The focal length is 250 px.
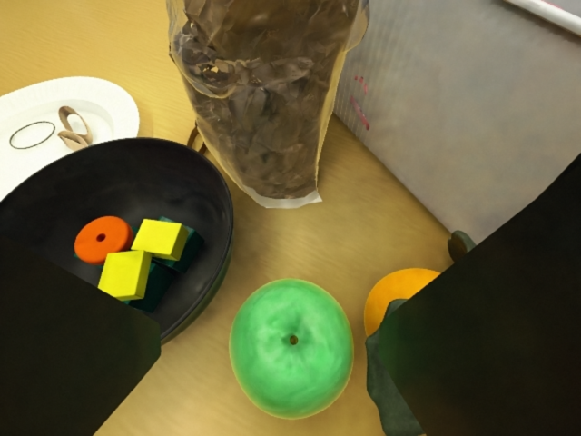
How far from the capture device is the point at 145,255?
0.586 feet

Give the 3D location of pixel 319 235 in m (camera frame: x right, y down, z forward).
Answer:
(0.027, 0.017, 0.240)

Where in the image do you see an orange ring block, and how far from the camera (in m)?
(94, 251), 0.186 m

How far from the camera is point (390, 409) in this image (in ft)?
0.399

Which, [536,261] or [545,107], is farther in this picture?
[545,107]

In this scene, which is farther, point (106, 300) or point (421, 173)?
point (421, 173)

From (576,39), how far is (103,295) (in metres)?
0.207

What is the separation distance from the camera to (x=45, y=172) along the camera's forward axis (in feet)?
0.632

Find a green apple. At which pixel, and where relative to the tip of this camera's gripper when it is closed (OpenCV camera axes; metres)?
(303, 326), offset (0.014, 0.017, 0.048)

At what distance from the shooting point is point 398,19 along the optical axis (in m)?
0.183

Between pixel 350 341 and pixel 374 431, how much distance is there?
8.2 cm

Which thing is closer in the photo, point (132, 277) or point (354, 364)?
point (132, 277)

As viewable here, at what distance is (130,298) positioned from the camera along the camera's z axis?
0.167 meters

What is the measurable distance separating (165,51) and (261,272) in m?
0.394

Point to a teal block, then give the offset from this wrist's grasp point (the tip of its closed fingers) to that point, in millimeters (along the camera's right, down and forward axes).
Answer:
(189,246), offset (-76, -18, 119)

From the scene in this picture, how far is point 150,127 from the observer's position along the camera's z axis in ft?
1.024

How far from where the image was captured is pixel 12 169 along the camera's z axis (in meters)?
0.280

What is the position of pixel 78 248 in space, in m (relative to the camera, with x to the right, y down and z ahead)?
(-0.158, 0.023, 0.186)

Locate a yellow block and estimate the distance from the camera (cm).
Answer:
(130, 268), 17.1 cm

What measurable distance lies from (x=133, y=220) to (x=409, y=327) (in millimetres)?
253

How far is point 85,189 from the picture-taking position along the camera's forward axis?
218 millimetres
